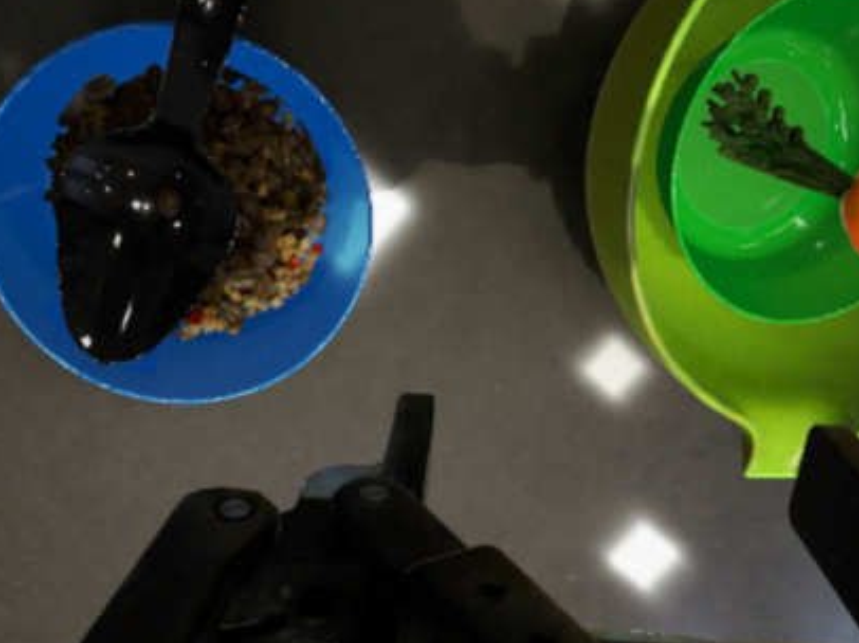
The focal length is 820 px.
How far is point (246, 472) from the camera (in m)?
0.347
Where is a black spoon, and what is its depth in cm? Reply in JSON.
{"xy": [147, 259], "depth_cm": 27.7}
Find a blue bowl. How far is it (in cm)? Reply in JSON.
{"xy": [7, 161], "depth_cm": 25.2}
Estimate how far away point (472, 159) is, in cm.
31.7
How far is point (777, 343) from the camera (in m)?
0.338
